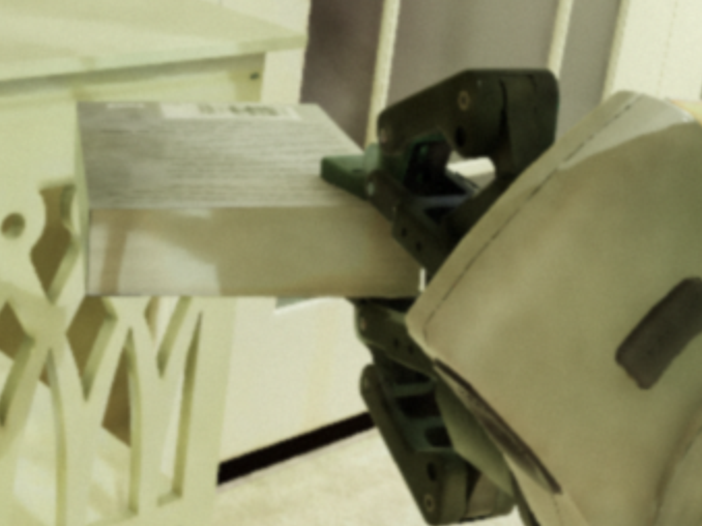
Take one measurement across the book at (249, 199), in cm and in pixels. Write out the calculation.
Real size ≈ 9.2 cm
Endpoints: (77, 199), (362, 199)
Size in the image = 362 − 77 = 285 px
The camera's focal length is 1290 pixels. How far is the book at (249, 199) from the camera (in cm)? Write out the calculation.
Depth = focal length × real size ÷ size in the image = 1290 × 9.2 ÷ 285 = 41.6 cm
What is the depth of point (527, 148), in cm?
34.1
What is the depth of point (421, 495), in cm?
37.9
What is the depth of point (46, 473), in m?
0.92
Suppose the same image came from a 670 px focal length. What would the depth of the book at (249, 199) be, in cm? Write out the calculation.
Depth = focal length × real size ÷ size in the image = 670 × 9.2 ÷ 285 = 21.6 cm
